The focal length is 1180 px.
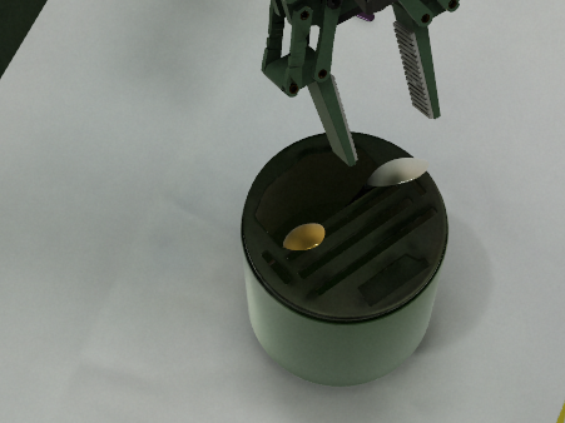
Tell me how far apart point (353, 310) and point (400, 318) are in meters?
0.04

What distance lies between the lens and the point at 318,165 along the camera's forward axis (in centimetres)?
90.7

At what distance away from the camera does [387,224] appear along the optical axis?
0.83 metres

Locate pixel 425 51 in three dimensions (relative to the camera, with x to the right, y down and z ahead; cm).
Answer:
(8.9, -10.0, 73.8)

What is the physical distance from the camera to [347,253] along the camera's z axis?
0.82m

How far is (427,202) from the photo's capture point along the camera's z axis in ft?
2.74

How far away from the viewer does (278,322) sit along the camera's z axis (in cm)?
86.6

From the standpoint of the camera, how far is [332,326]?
0.81 metres

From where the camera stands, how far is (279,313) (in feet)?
2.76

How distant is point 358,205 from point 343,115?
118mm

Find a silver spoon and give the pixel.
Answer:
[416, 169]

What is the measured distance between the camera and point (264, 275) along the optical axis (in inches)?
32.28

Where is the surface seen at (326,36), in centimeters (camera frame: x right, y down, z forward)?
(2.6, -10.2, 69.2)
